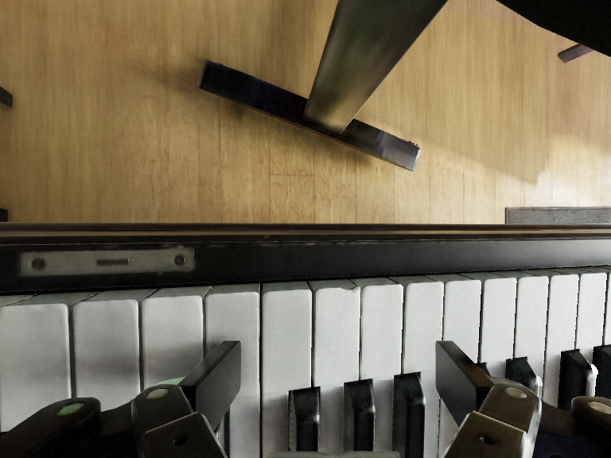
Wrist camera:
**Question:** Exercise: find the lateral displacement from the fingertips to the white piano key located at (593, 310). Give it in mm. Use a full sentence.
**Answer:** Seen from the wrist camera, the white piano key located at (593, 310) is offset from the fingertips by 162 mm right.

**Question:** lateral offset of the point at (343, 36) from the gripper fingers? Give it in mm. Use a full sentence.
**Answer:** To line the gripper up with the point at (343, 36), it needs to move 6 mm right.

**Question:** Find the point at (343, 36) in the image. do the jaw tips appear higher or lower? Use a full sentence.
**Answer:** The jaw tips are lower in the image.

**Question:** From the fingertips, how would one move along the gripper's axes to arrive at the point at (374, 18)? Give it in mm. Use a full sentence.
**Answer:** The end effector reaches the point at (374, 18) with its fingertips after moving 45 mm right, 332 mm up and 225 mm forward.

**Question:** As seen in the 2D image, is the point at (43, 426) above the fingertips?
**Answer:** No.

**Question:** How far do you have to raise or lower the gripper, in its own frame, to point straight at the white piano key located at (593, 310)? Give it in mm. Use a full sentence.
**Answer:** From the hand camera's perspective, the white piano key located at (593, 310) is offset from the gripper centerline by 8 mm up.

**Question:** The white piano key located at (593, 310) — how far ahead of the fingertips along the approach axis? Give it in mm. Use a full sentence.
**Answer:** The forward distance from the fingertips along the approach axis to the white piano key located at (593, 310) is 43 mm.

